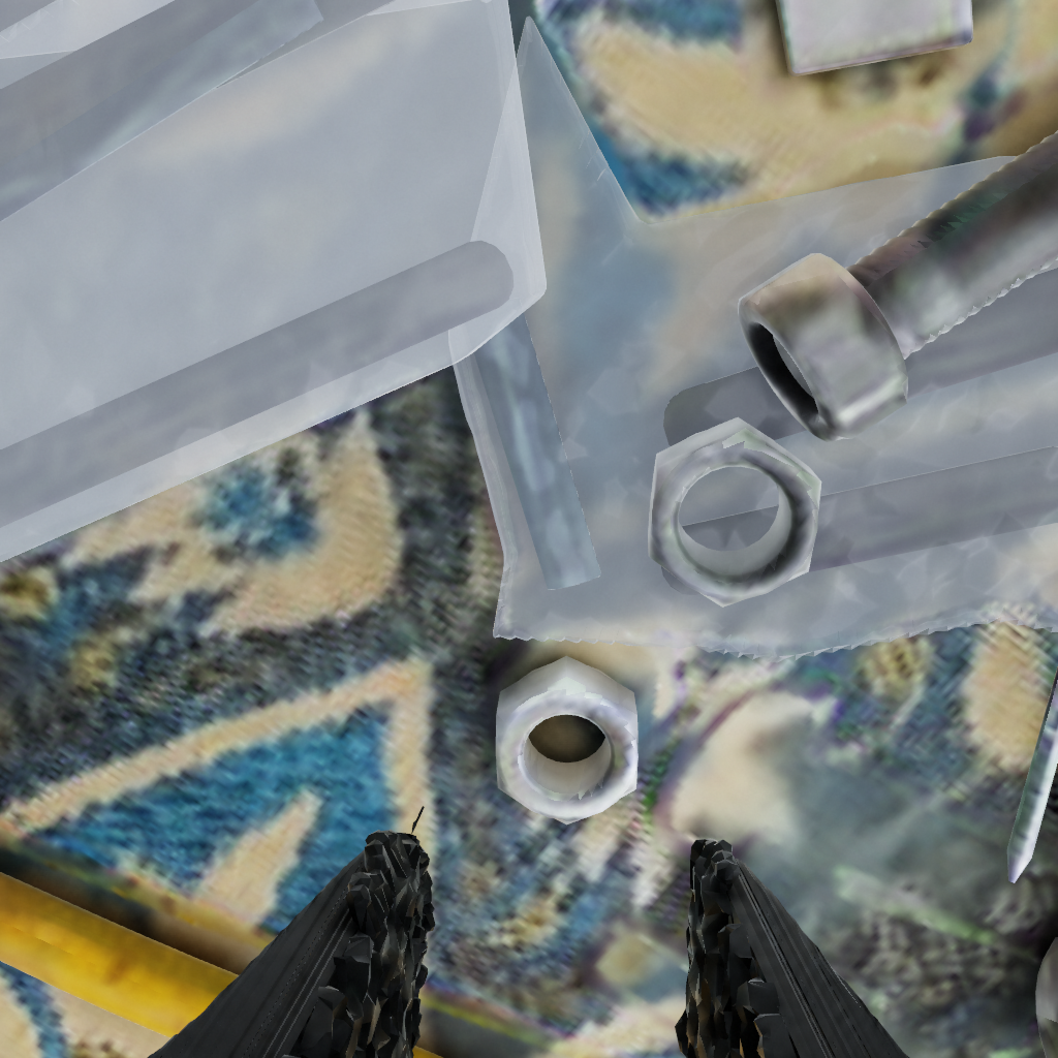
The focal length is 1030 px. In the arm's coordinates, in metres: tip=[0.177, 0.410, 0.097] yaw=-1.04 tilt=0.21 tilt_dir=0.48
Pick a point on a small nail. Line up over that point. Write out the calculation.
Small nail: at (1034, 785)
Going straight down, the gripper lands at: (556, 805)
Error right in the image ≈ 0.050 m
Error up in the image ≈ 0.006 m
Image right, in the arm's axes = (cos(yaw), sin(yaw)) = (cos(-1.04), sin(-1.04)) = (0.506, -0.862)
Image up, in the arm's axes = (-sin(yaw), cos(yaw)) = (0.862, 0.506)
Move = error right * image right + error up * image up = 0.050 * (0.506, -0.862) + 0.006 * (0.862, 0.506) = (0.030, -0.040) m
New position = tip + move = (0.177, 0.410) + (0.030, -0.040) = (0.207, 0.370) m
Distance to move = sqrt(0.030^2 + (-0.040)^2) = 0.050 m
Lined up already (within 0.02 m)? 0.050 >= 0.02, so no
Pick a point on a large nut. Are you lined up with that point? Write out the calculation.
Large nut: at (729, 574)
Going straight down, the gripper lands at: (556, 805)
Error right in the image ≈ 0.015 m
Error up in the image ≈ 0.028 m
Image right, in the arm's axes = (cos(yaw), sin(yaw)) = (cos(-1.04), sin(-1.04)) = (0.506, -0.862)
Image up, in the arm's axes = (-sin(yaw), cos(yaw)) = (0.862, 0.506)
Move = error right * image right + error up * image up = 0.015 * (0.506, -0.862) + 0.028 * (0.862, 0.506) = (0.032, 0.001) m
New position = tip + move = (0.177, 0.410) + (0.032, 0.001) = (0.209, 0.411) m
Distance to move = sqrt(0.032^2 + 0.001^2) = 0.032 m
Lined up (within 0.02 m)? 0.032 >= 0.02, so no
